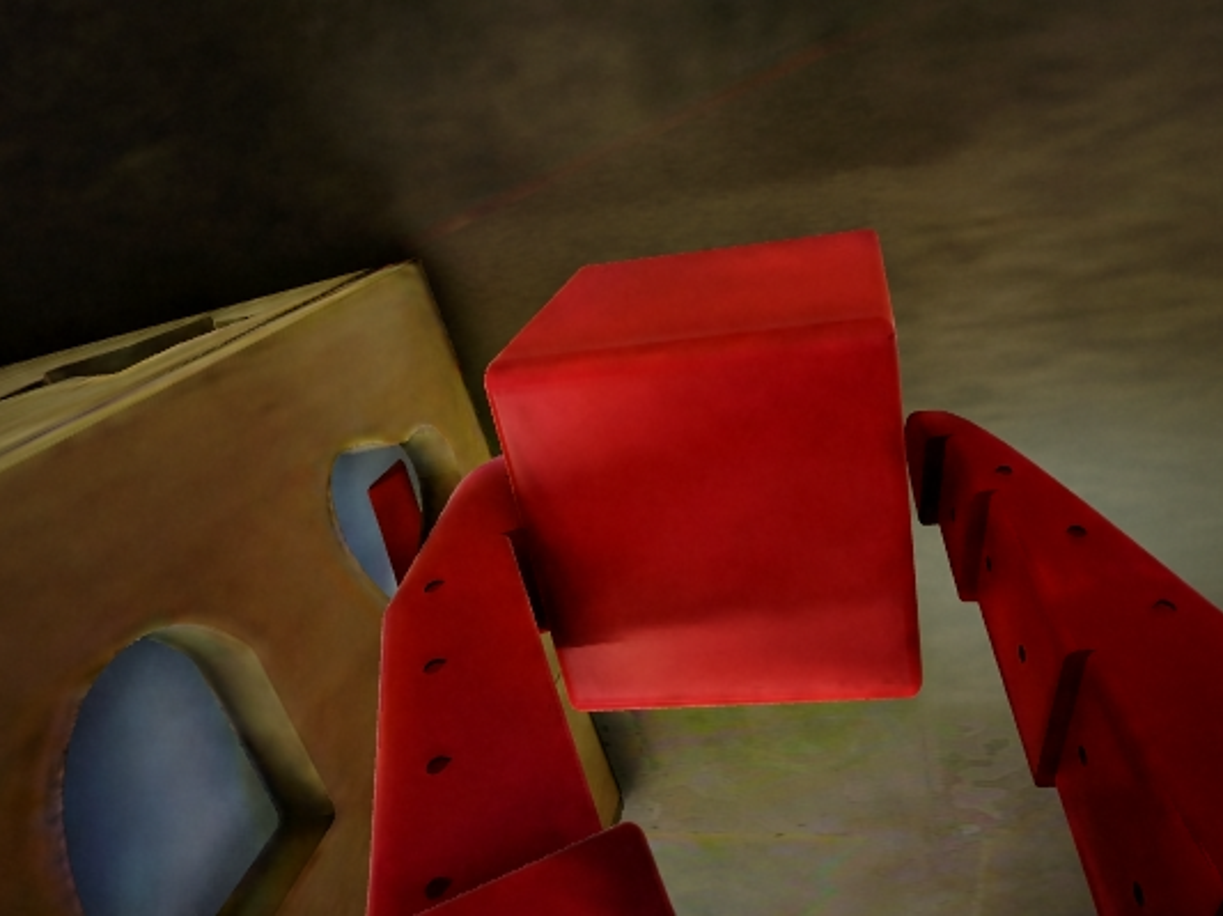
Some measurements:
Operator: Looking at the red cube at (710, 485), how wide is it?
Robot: Around 35 millimeters
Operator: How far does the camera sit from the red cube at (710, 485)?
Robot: Around 86 millimeters
